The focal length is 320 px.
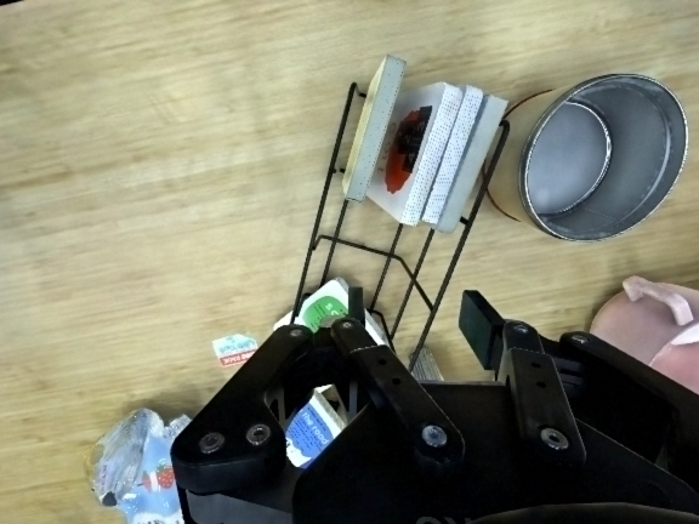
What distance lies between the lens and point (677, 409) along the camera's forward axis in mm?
81

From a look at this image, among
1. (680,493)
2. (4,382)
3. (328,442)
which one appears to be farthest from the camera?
(4,382)

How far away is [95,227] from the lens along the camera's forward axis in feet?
1.07

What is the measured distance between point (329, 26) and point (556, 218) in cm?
25.7

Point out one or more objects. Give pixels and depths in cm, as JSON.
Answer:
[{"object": "round metal container", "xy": [632, 154], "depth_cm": 25.6}, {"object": "white book", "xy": [363, 138], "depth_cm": 19.8}, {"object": "black rack", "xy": [296, 313], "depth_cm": 29.8}]

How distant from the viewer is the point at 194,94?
0.28 m

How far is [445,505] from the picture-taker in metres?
0.06

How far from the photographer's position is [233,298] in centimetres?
35.2

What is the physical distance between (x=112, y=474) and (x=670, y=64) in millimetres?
681

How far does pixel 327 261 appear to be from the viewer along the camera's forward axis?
334 mm

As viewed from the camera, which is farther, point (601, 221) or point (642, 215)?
point (601, 221)

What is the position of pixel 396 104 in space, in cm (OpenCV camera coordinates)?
(3.9, -13.0, 26.5)

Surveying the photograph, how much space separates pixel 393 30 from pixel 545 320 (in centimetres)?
33.5

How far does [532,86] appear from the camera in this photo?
282 millimetres

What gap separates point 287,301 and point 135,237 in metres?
0.16

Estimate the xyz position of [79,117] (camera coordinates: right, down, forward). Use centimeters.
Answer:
(-23.9, -12.9, 29.1)

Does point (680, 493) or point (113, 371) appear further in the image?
point (113, 371)

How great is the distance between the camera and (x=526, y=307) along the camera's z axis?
0.36 m
